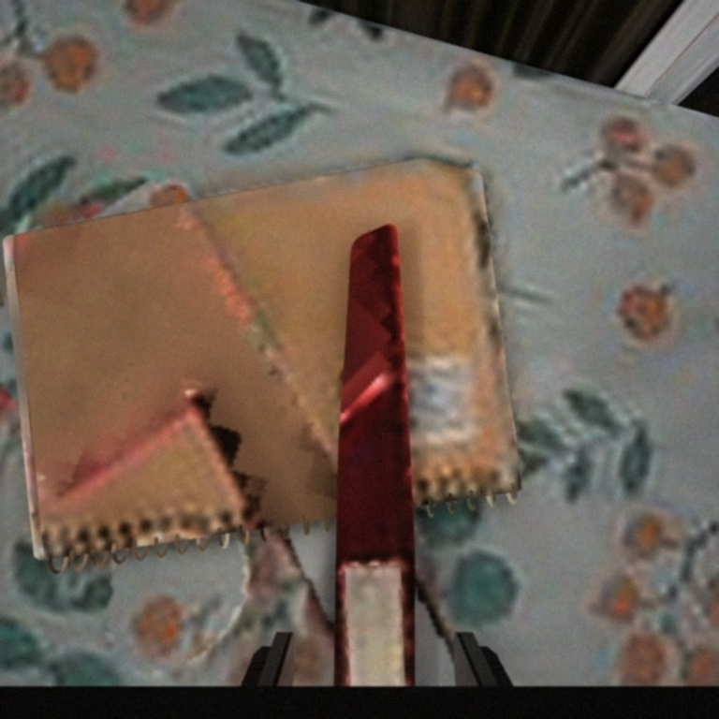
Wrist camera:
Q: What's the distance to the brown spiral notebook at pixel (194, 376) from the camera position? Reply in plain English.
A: The depth is 199 millimetres.
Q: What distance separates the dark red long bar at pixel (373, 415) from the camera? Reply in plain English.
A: I'd estimate 181 millimetres.
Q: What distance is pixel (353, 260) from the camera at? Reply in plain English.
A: Looks like 184 millimetres.
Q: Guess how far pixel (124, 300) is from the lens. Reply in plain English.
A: About 203 millimetres from the camera.
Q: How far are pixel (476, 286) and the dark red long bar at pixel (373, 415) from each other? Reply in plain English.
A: 74 millimetres or so.
